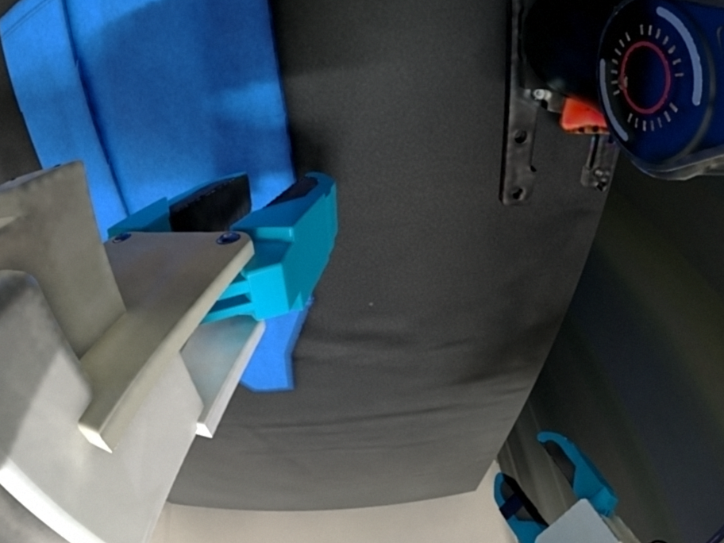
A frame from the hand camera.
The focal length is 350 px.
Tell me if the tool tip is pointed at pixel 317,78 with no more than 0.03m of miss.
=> No.
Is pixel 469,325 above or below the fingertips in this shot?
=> Below.
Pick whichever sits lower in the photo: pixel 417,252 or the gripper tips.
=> Pixel 417,252.
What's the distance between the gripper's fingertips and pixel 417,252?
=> 0.126m.
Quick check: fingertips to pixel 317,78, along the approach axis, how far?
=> 0.027m.
